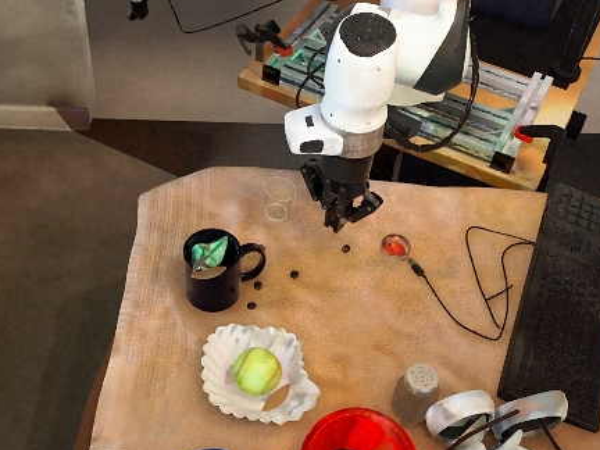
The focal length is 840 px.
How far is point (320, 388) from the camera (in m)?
1.149
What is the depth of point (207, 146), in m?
2.628
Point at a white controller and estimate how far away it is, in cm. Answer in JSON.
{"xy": [446, 413], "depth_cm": 104.8}
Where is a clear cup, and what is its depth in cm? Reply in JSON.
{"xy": [278, 210], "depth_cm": 132.7}
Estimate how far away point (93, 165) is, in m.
2.537
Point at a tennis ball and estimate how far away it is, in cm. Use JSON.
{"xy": [254, 372], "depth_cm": 109.3}
